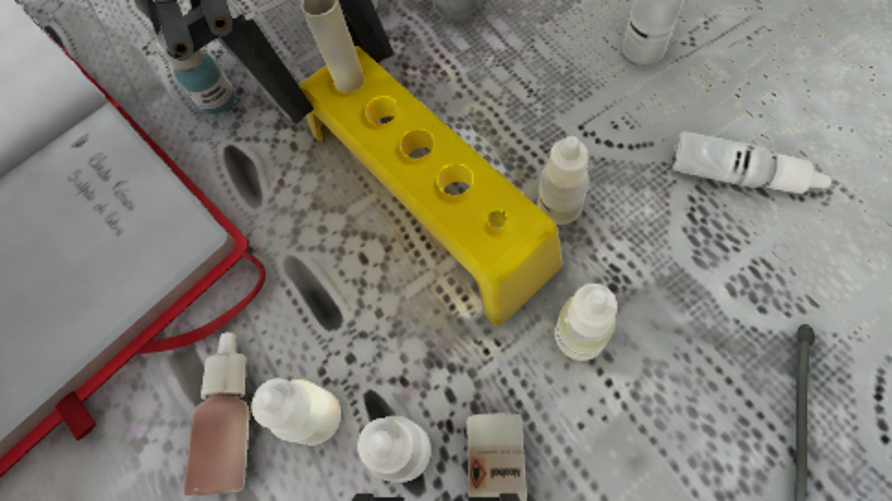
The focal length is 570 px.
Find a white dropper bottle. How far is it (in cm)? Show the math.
Pixel: (712, 151)
Endpoints: (674, 150), (775, 170)
Span in pixels = √((775 - 674)² + (170 - 150)²) = 103 px
Physical span ≈ 5.0 cm
Distance = focal length · physical span / span in pixels = 570 · 5.0 / 103 = 27.7 cm
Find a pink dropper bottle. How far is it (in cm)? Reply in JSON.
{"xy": [218, 468], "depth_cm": 23.5}
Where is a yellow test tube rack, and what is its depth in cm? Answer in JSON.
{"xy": [529, 236], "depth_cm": 24.7}
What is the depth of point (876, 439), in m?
0.25
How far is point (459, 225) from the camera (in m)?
0.25
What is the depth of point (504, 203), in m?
0.26
